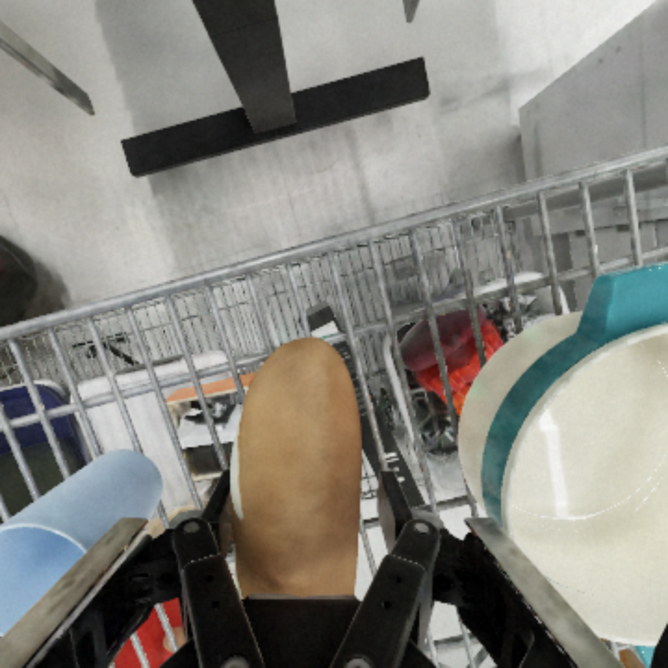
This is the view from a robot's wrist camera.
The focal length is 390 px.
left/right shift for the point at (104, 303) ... 9.4 cm to the left
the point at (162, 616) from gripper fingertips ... 12.2 cm
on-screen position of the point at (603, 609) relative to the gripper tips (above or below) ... below
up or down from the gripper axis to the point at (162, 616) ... down
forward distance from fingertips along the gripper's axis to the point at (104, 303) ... 1.1 cm
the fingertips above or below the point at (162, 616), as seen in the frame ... above
